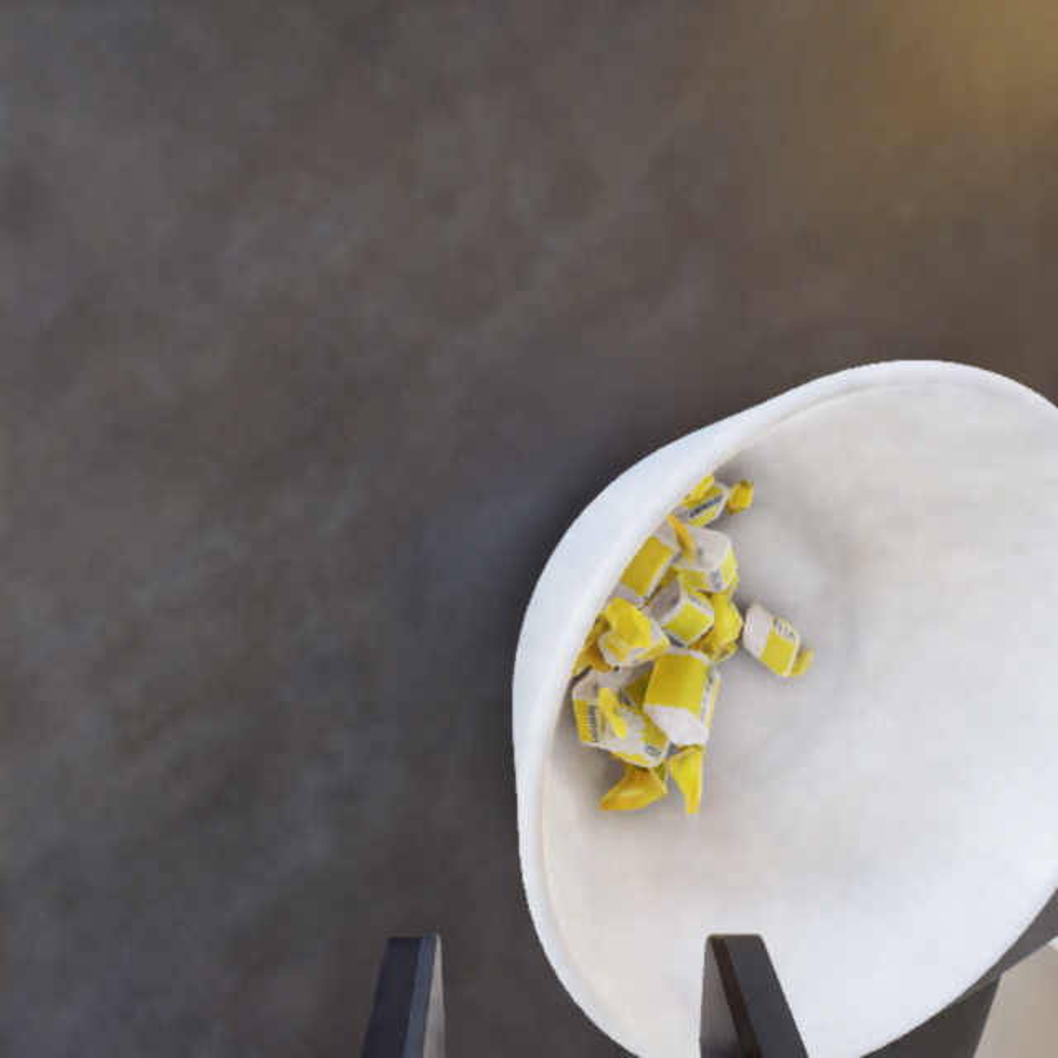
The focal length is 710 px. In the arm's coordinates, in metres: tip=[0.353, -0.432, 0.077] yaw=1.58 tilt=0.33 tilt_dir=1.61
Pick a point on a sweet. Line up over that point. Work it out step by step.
Sweet: pixel (637, 748)
Going straight down, the gripper lands at: (425, 678)
Error right in the image ≈ 0.049 m
Error up in the image ≈ -0.012 m
Image right, in the arm's axes = (cos(yaw), sin(yaw)) = (cos(1.58), sin(1.58)) = (-0.009, 1.000)
Image up, in the arm's axes = (-sin(yaw), cos(yaw)) = (-1.000, -0.009)
Move = error right × image right + error up × image up = 0.049 × (-0.009, 1.000) + (-0.012) × (-1.000, -0.009) = (0.012, 0.049) m
Target = tip + move = (0.353, -0.432) + (0.012, 0.049) = (0.365, -0.383) m
Length of the move = √(0.012² + 0.049²) = 0.050 m
Lined up before the move (within 0.02 m)? 0.050 ≥ 0.02, so no
